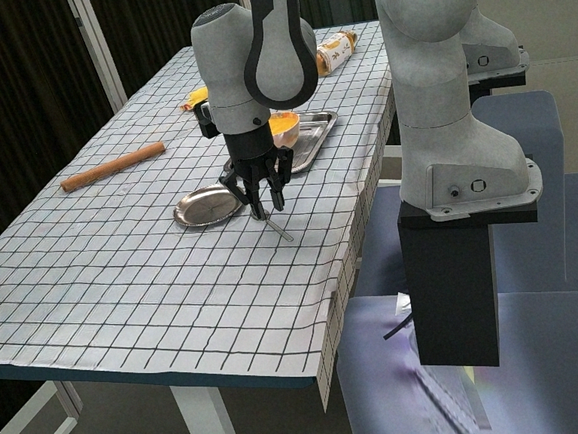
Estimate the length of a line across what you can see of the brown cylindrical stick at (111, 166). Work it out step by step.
True span ≈ 23.4 cm
Edge pixels: (62, 187), (163, 145)
Span in the image = √((163 − 62)² + (187 − 145)²) = 109 px
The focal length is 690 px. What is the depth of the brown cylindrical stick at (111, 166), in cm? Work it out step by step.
Depth = focal length × true span / span in the image = 690 × 23.4 / 109 = 148.1 cm
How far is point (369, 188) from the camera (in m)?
1.267
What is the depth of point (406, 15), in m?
0.861
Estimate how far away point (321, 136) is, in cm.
138.8
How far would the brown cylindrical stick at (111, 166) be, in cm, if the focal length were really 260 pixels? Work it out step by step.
Depth = focal length × true span / span in the image = 260 × 23.4 / 109 = 55.8 cm
